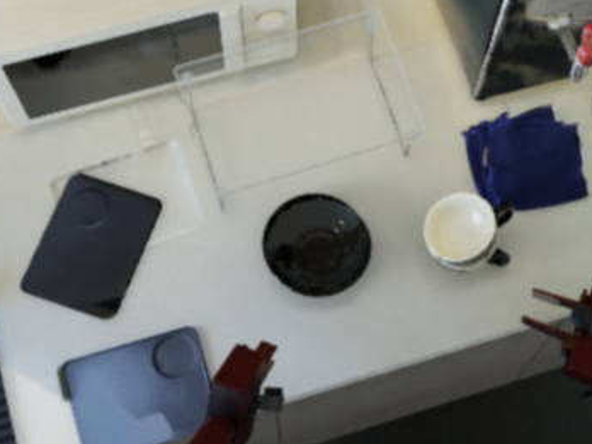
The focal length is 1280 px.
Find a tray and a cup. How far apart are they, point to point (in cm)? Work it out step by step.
Tray: at (128, 407), depth ~ 179.8 cm
Cup: at (470, 228), depth ~ 188.1 cm
Difference across the image ~ 54.2 cm
Depth difference = 188.1 - 179.8 = 8.3 cm
Total distance = sqrt(difference across the image**2 + depth difference**2) = sqrt(54.2**2 + 8.3**2) = 54.8 cm
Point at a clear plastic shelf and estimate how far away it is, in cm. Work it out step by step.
Pixel: (279, 133)
Edge pixels: (195, 140), (404, 76)
Size in the image = sqrt((404 - 195)**2 + (140 - 76)**2) = 219 px
True size ~ 31.6 cm
Depth = focal length * true size / size in the image = 1280 * 31.6 / 219 = 184.7 cm
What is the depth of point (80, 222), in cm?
189.6
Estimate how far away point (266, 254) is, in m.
1.86
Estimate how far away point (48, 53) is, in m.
1.75
